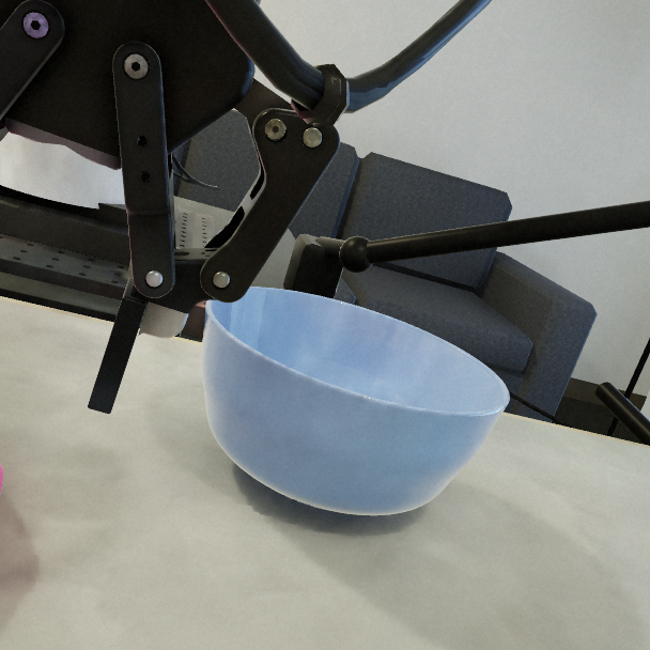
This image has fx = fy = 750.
Operator: Give the depth of the blue bowl @ (349, 406) relative to the camera. Measure in inches. Roughly is fine. Digits only.
Robot: 11
Operator: Give the depth of the spot at (160, 548) relative to the camera. Measure in inches. Roughly is fine. Digits only.
Robot: 11
Operator: Give the depth of the spot at (234, 338) relative to the camera. Measure in inches. Roughly is fine. Digits only.
Robot: 12
Operator: Give the depth of the spot at (510, 598) relative to the camera. Measure in inches. Roughly is fine. Digits only.
Robot: 13
Operator: Give the depth of the spot at (120, 245) relative to the camera. Measure in inches. Roughly is fine. Digits only.
Robot: 25
Operator: Give the depth of the spot at (633, 206) relative to the camera. Measure in inches. Roughly is fine. Digits only.
Robot: 24
Operator: Depth to the spot at (237, 568), please. Measure in inches. Roughly is fine. Digits only.
Robot: 11
Operator: The spot at (40, 489) is how far from the camera? Measure in inches. Roughly is fine. Digits only.
Robot: 12
